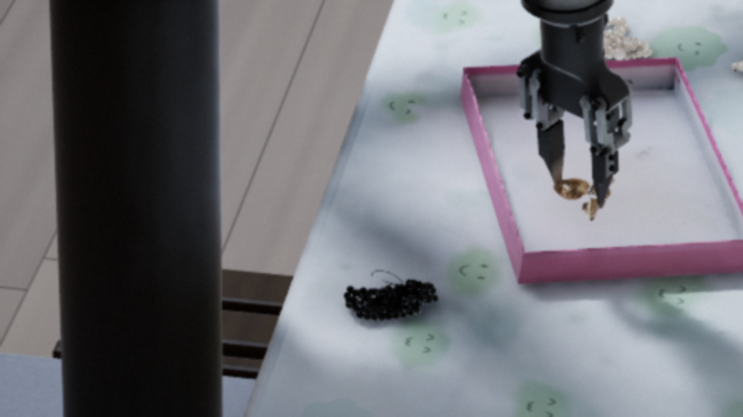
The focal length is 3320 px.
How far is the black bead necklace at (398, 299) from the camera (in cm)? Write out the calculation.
Real span ≈ 7.2 cm
Opposite edges: (345, 305), (437, 295)
Apparent span = √((437 - 345)² + (305 - 295)²) = 93 px
Distance from the camera = focal length · real span / apparent span = 3320 · 7.2 / 93 = 257.0 cm
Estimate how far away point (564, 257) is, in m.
2.64
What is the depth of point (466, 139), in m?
2.85
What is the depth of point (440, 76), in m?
2.95
